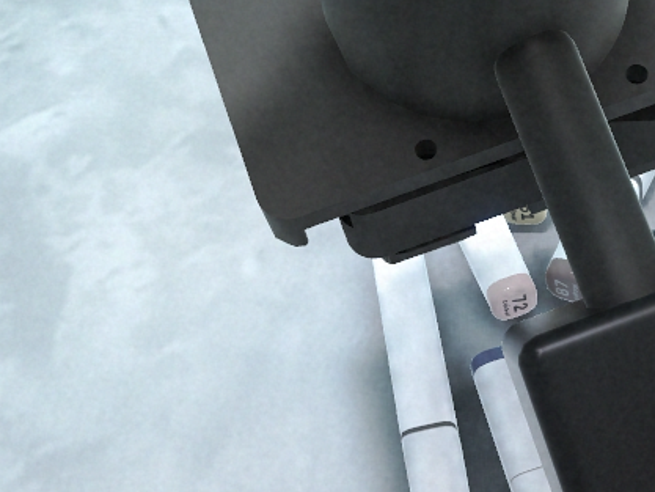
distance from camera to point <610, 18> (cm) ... 20.1
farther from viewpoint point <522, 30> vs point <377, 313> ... point <377, 313>
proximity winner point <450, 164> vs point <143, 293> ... point <450, 164>
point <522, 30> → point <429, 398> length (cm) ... 13.6
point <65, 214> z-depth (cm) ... 39.4
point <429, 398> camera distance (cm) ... 30.1
